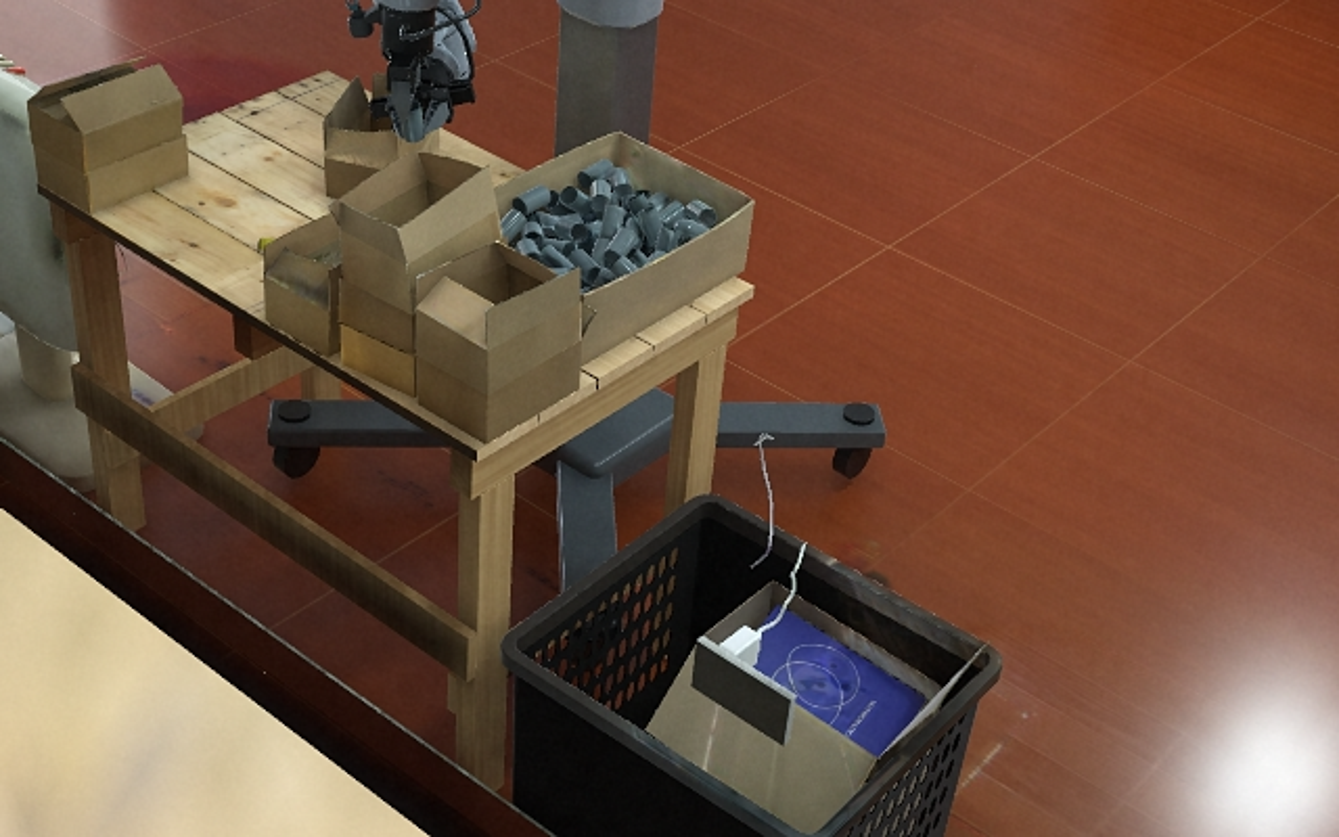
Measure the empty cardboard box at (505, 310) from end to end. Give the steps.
Physical size: about 21.7 cm
Endpoints: (416, 352), (579, 277)
Size in pixels = sqrt((579 - 416)^2 + (352 - 277)^2) = 179 px
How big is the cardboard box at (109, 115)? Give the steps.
Physical size: about 21.6 cm
Endpoints: (31, 139), (181, 94)
Size in pixels = sqrt((181 - 31)^2 + (139 - 94)^2) = 157 px
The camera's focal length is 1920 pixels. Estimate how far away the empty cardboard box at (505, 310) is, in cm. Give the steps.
Depth = focal length * physical size / size in pixels = 1920 * 21.7 / 179 = 232.8 cm
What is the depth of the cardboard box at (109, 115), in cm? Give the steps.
Depth = focal length * physical size / size in pixels = 1920 * 21.6 / 157 = 264.2 cm
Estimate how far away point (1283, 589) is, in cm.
326.6
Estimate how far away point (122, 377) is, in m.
2.985
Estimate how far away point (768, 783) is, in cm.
244.6
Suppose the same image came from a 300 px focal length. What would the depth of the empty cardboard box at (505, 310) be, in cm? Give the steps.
Depth = focal length * physical size / size in pixels = 300 * 21.7 / 179 = 36.4 cm
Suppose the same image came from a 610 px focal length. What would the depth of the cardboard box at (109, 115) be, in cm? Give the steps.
Depth = focal length * physical size / size in pixels = 610 * 21.6 / 157 = 83.9 cm
